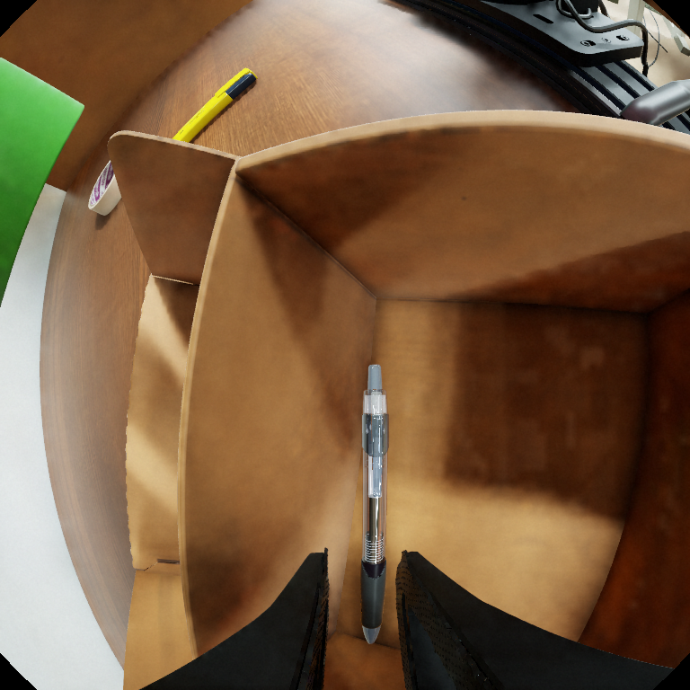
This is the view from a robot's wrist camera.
**Note to self: check how much farther the yellow highlighter at (x=205, y=115) is from the camera than the spot at pixel (x=262, y=288). Answer in a sentence.**
It's 0.165 m farther away.

**How far is the yellow highlighter at (x=205, y=115) to the spot at pixel (x=345, y=17)? Answer in a sentence.**
The distance is about 0.185 m.

**Looking at this photo, what's the depth of the spot at pixel (x=619, y=463)? Answer in a sentence.**
It's roughly 0.092 m from the lens.

**If I'm looking through this camera, how far away is the spot at pixel (x=543, y=409)? Answer in a sentence.**
It's about 0.110 m away.

**Which has the larger distance to the camera, the spot at pixel (x=186, y=181) or the spot at pixel (x=345, y=17)? Answer in a sentence.**
I'd go with the spot at pixel (x=345, y=17).

